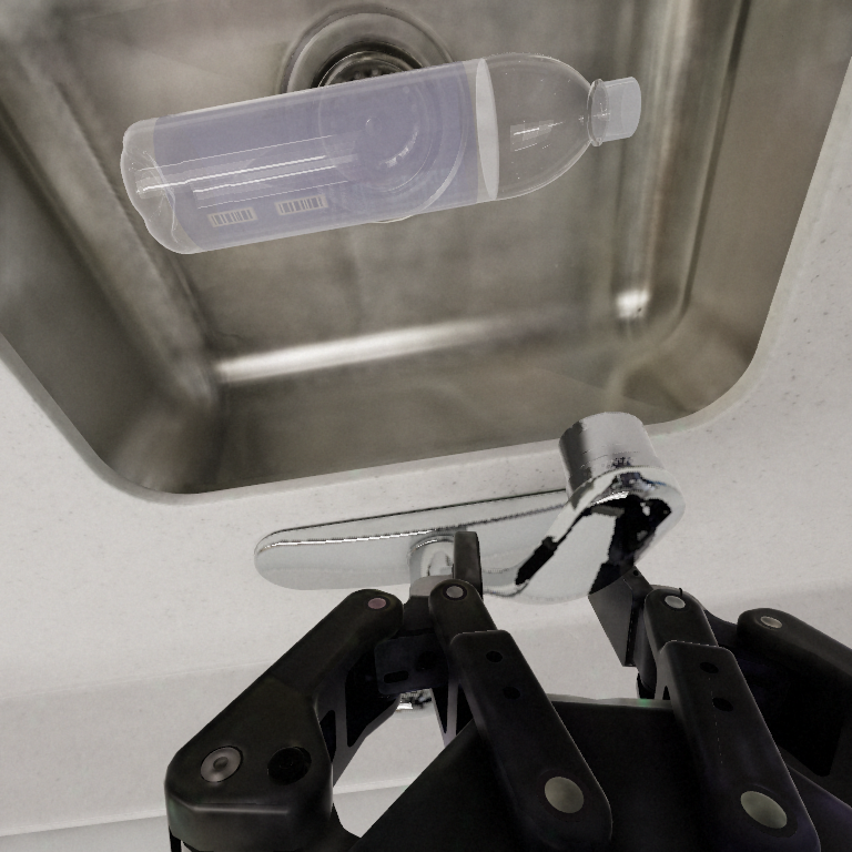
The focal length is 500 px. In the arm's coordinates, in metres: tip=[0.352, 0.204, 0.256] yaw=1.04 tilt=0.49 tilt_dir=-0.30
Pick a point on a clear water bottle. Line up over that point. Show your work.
Clear water bottle: at (304, 154)
Where the gripper would land: (449, 254)
Error right in the picture ~ -0.084 m
Error up in the picture ~ 0.082 m
Picture right, in the arm's axes = (cos(yaw), sin(yaw)) = (cos(1.04), sin(1.04)) = (0.506, 0.862)
Picture up, in the arm's axes = (-sin(yaw), cos(yaw)) = (-0.862, 0.506)
Move = error right * picture right + error up * picture up = -0.084 * (0.506, 0.862) + 0.082 * (-0.862, 0.506) = (-0.113, -0.031) m
New position = tip + move = (0.352, 0.204) + (-0.113, -0.031) = (0.239, 0.173) m
Length of the move = sqrt((-0.113)**2 + (-0.031)**2) = 0.117 m
Lined up before moving (within 0.02 m)? 0.117 >= 0.02, so no
